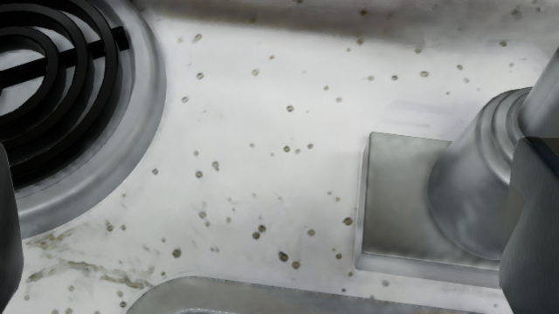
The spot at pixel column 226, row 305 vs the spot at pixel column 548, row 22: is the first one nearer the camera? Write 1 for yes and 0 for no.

1

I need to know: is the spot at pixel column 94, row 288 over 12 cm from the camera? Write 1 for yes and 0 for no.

1

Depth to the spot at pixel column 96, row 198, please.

From the viewpoint of this photo, the spot at pixel column 96, row 198 is 24.8 cm away.

